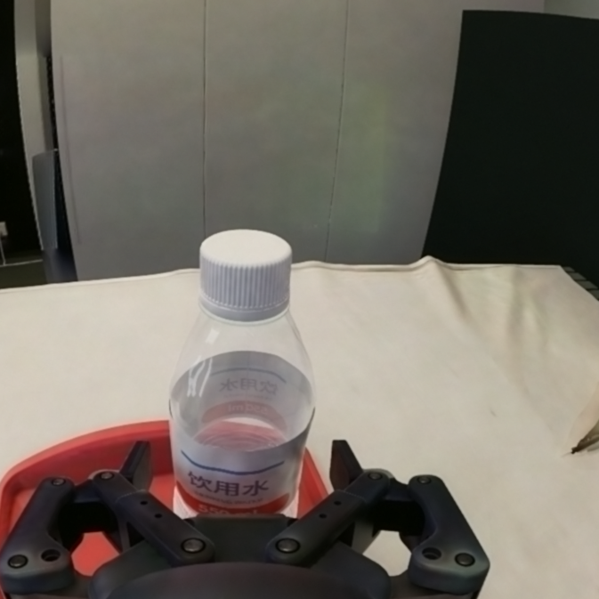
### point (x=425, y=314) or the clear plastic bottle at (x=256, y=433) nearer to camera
clear plastic bottle at (x=256, y=433)

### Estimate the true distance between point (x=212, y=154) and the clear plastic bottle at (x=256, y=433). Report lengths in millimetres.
1062

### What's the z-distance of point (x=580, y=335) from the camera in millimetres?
579

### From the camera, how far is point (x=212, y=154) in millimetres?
1072

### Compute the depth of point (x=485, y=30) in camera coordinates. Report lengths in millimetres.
958

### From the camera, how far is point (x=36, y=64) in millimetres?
810

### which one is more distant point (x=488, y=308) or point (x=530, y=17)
point (x=530, y=17)

